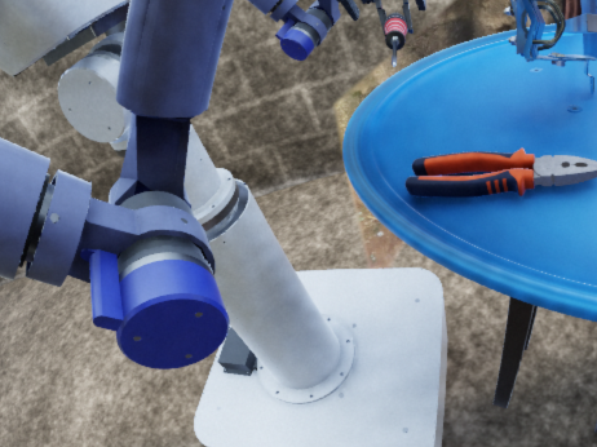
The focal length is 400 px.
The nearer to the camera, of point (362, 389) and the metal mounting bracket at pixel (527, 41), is the metal mounting bracket at pixel (527, 41).
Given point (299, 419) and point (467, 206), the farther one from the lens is point (299, 419).
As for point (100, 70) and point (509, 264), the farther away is point (100, 70).
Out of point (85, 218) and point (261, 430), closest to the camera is point (85, 218).
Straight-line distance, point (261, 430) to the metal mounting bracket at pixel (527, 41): 89.1 cm.
